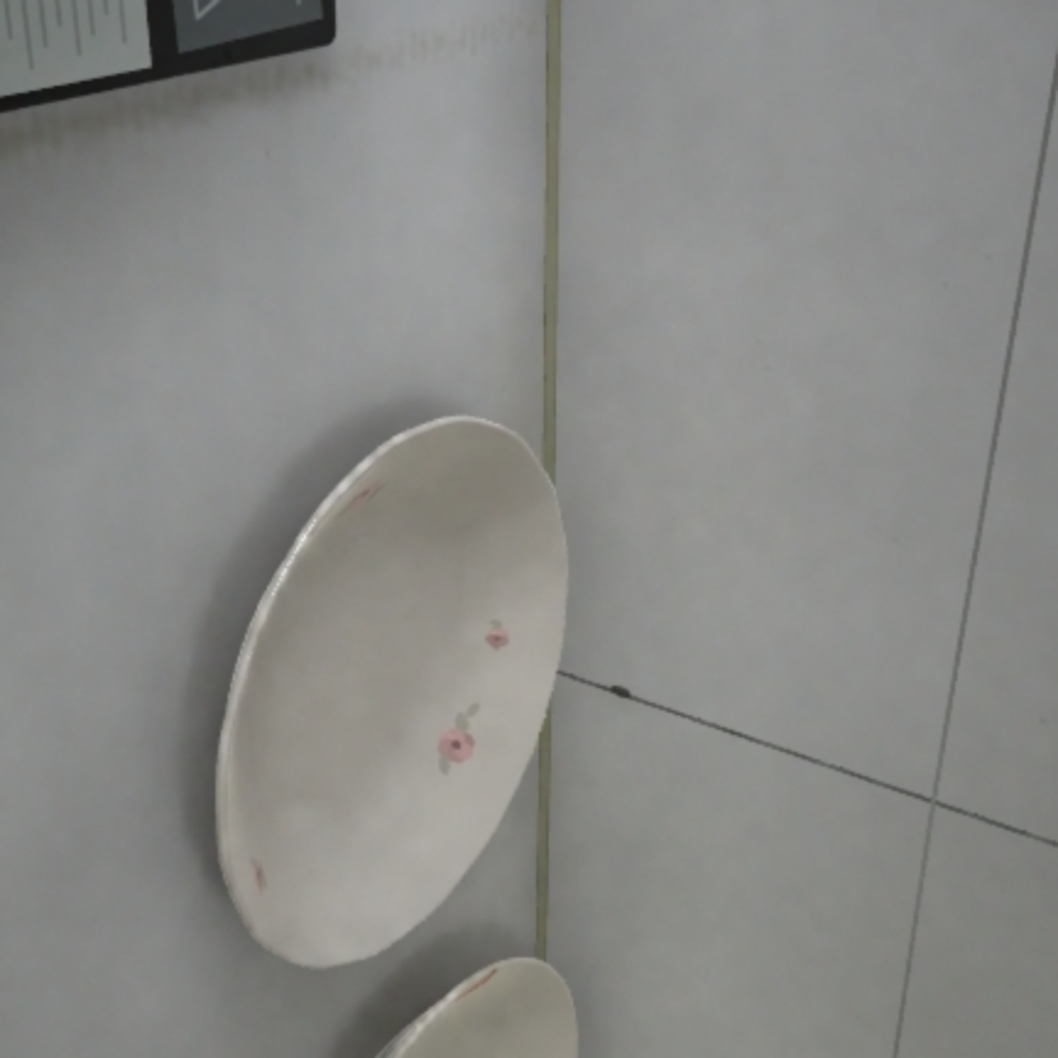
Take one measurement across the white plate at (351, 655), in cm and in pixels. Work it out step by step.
Physical size ≈ 18.5 cm
Edge pixels: (299, 964), (481, 419)
Size in pixels = √((481 − 299)² + (964 − 419)²) = 575 px
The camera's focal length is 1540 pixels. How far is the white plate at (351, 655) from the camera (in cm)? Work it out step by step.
Distance from the camera = focal length × physical size / size in pixels = 1540 × 18.5 / 575 = 49.5 cm
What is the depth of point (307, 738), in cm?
51.3
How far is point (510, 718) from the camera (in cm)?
57.8
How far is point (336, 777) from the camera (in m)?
0.533
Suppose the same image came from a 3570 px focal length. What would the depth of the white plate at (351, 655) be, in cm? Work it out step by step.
Distance from the camera = focal length × physical size / size in pixels = 3570 × 18.5 / 575 = 114.9 cm
